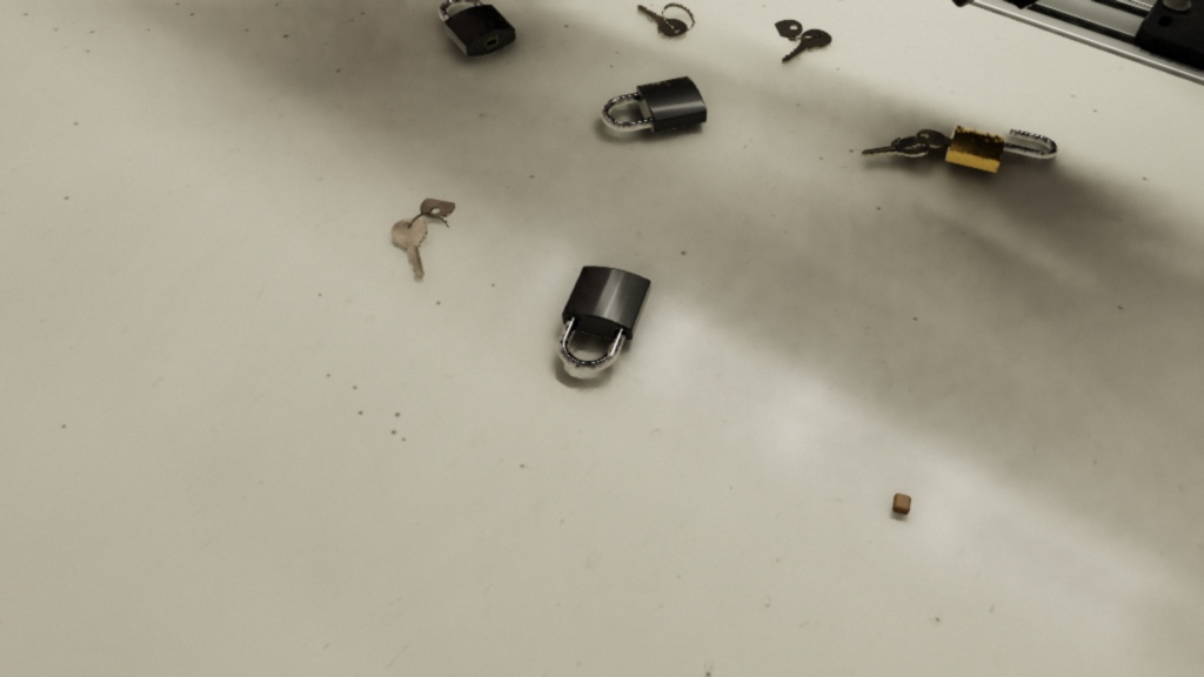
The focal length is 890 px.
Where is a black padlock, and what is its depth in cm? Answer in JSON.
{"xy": [674, 99], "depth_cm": 45.8}
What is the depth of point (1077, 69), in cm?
48.6
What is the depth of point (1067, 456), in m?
0.342
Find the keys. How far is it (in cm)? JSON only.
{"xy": [412, 236], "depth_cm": 41.8}
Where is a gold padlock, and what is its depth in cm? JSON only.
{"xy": [965, 140], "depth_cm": 43.5}
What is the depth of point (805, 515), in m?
0.330
